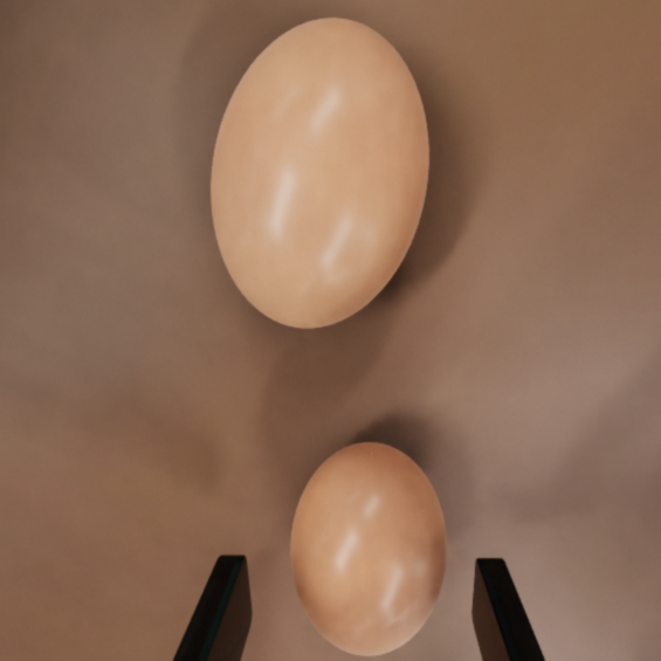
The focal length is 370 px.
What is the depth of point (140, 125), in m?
0.095
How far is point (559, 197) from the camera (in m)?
0.100
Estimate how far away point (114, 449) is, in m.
0.122
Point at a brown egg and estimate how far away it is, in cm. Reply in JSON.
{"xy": [366, 569], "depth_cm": 8.3}
